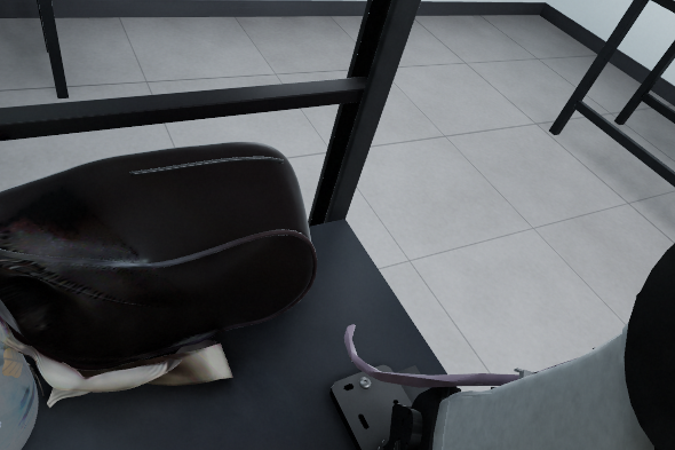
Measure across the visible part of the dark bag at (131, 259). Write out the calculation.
Physical span ≈ 18.4 cm
Endpoints: (100, 159), (161, 353)
Span in pixels = √((161 - 100)² + (353 - 159)²) = 203 px
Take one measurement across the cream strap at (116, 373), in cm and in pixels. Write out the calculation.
Physical span ≈ 16.0 cm
Endpoints: (39, 371), (232, 376)
Span in pixels = √((232 - 39)² + (376 - 371)²) = 193 px
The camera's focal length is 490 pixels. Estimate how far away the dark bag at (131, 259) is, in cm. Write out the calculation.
Depth = focal length · physical span / span in pixels = 490 · 18.4 / 203 = 44.4 cm
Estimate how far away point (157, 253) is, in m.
0.41
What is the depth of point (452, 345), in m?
1.47
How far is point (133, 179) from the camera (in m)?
0.41
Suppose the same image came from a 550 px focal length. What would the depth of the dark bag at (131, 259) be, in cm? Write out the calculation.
Depth = focal length · physical span / span in pixels = 550 · 18.4 / 203 = 49.9 cm
